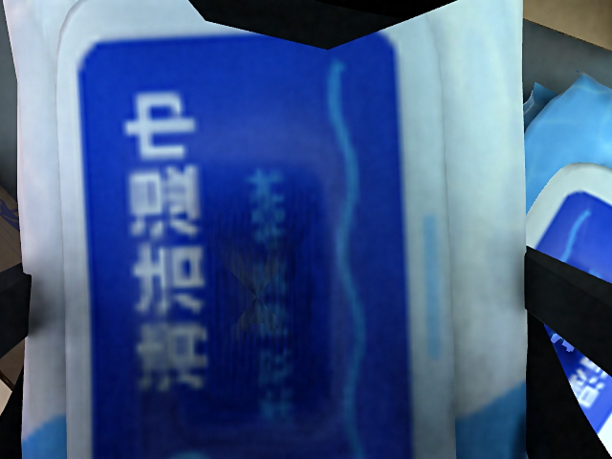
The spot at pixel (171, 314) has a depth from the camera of 9.8cm.
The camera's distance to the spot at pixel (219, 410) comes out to 9.8cm.
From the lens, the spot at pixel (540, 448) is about 11.3cm away.
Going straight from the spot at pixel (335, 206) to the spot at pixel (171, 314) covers 3.1cm.
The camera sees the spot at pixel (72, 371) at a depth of 9.7cm.
